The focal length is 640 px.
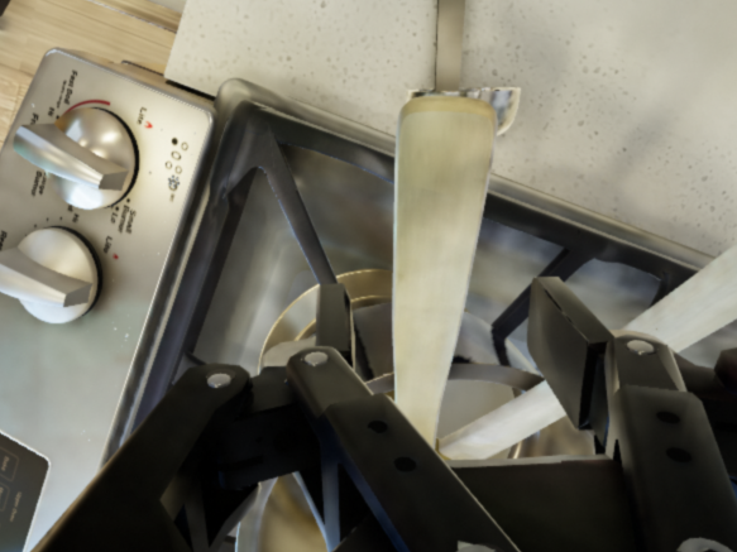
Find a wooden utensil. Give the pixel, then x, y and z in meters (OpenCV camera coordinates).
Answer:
(427,296), at (0.018, 0.006, 0.200)

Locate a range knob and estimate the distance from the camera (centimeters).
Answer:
[51, 263], 32.3 centimeters

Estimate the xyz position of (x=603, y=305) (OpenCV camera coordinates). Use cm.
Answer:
(14.6, 1.7, 41.5)

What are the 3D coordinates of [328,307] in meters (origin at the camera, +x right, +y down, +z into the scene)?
(-0.010, 0.007, 0.152)

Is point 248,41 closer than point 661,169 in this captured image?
Yes

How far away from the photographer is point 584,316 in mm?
147

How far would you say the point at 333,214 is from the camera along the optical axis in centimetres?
37.4

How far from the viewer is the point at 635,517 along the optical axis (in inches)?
3.42

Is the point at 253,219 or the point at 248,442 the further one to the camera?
the point at 253,219

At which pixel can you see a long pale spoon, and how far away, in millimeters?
(721, 300), 193 millimeters

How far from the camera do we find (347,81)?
348mm

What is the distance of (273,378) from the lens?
128mm

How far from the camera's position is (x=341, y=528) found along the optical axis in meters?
0.105

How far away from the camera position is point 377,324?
0.306 meters

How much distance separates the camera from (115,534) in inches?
3.23

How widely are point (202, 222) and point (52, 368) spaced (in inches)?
5.14

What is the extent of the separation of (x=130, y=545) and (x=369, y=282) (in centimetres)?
33.6

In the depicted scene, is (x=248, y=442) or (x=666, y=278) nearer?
(x=248, y=442)

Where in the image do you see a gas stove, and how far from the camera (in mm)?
[245,145], 307 mm

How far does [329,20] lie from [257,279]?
0.163m

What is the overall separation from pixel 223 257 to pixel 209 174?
0.150 feet
